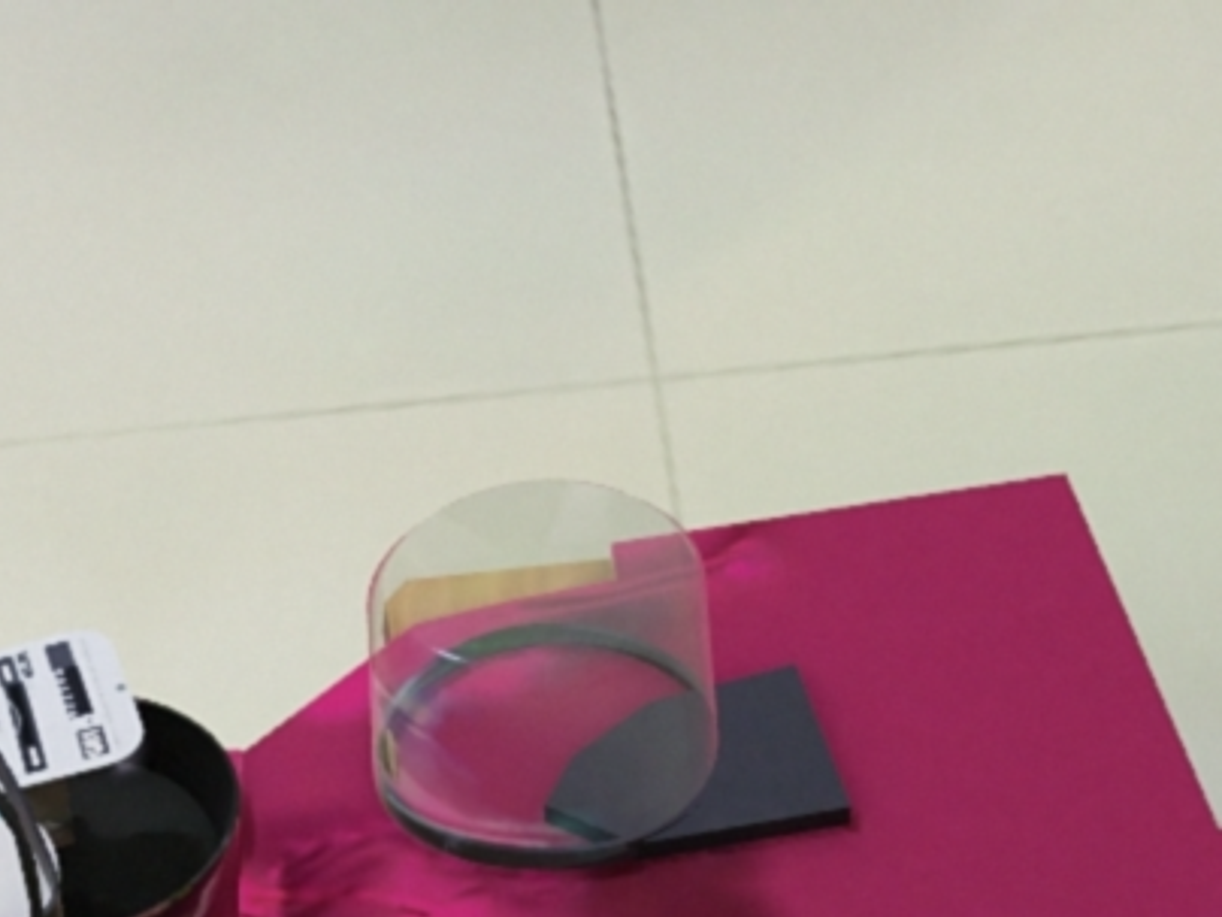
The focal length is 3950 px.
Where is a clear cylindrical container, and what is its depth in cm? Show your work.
Position in the image: (488, 721)
Opposite edges: (557, 478), (623, 859)
Span in pixels = √((623 − 557)² + (859 − 478)²) = 387 px
Physical span ≈ 19.4 cm
Depth = focal length × physical span / span in pixels = 3950 × 19.4 / 387 = 198.0 cm
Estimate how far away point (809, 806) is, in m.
1.966
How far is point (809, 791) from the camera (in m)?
1.974
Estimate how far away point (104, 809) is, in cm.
203.8
